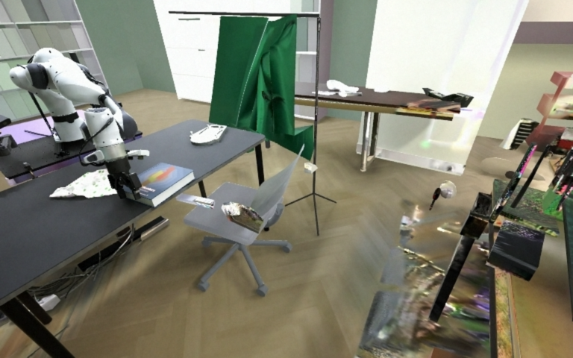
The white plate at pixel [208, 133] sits 157.1 centimetres from the camera.
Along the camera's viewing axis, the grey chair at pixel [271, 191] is 113.9 centimetres out.
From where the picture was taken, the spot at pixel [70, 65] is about 100.7 centimetres away.
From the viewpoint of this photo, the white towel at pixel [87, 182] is 113.3 centimetres away.
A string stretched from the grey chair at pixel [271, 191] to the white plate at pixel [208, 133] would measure 68.5 centimetres.
